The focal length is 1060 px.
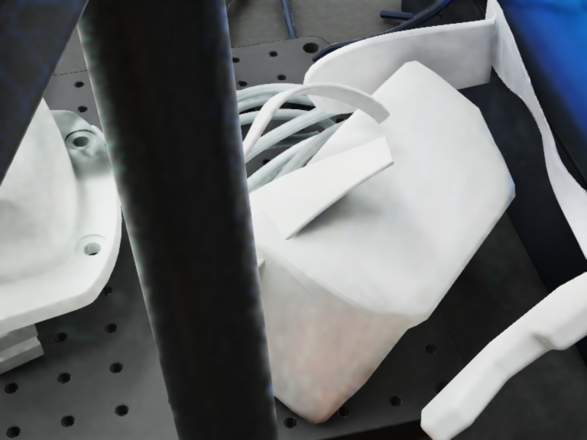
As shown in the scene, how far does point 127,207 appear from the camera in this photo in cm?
18.6

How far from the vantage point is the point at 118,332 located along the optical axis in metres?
0.532

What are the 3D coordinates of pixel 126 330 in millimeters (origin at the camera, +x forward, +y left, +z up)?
(533, 84, -56)

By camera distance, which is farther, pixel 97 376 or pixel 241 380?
pixel 97 376

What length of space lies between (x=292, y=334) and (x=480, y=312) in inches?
5.54

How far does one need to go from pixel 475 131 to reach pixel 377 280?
115 mm

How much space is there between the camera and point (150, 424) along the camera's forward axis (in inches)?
19.44

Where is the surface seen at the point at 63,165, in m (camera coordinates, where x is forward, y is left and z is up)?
(0.507, 0.110, 0.026)

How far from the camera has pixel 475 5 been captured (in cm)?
59.5

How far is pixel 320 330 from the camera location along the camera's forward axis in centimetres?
44.7

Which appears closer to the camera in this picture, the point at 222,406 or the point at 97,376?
the point at 222,406

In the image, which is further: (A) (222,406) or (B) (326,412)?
(B) (326,412)

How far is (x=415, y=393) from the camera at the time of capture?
0.502 m

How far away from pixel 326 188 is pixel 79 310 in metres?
0.171

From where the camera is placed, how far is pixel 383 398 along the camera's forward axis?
1.642ft

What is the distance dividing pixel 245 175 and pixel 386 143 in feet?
0.853

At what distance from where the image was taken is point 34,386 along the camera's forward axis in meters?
0.510
